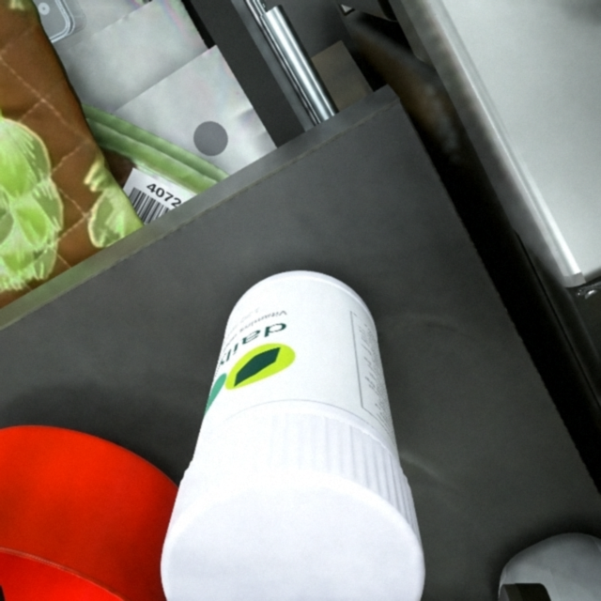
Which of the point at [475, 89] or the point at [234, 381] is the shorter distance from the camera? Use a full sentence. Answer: Comparing the point at [475, 89] and the point at [234, 381], the smaller distance from the camera belongs to the point at [475, 89].
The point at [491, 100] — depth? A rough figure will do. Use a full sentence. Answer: The point at [491, 100] lies at roughly 6 inches from the camera.
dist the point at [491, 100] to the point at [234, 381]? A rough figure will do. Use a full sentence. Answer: The straight-line distance between the point at [491, 100] and the point at [234, 381] is 3 inches.
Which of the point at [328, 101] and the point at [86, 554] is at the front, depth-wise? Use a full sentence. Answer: Depth-wise, of the point at [328, 101] and the point at [86, 554], the nearer is the point at [86, 554].
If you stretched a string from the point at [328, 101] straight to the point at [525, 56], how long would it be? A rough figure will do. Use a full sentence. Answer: Measured point to point, the point at [328, 101] and the point at [525, 56] are 7 inches apart.
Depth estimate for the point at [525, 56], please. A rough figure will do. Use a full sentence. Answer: The point at [525, 56] has a depth from the camera of 6 inches.
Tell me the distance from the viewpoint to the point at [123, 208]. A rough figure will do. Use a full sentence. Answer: Along the camera's viewing axis, the point at [123, 208] is 11 inches out.
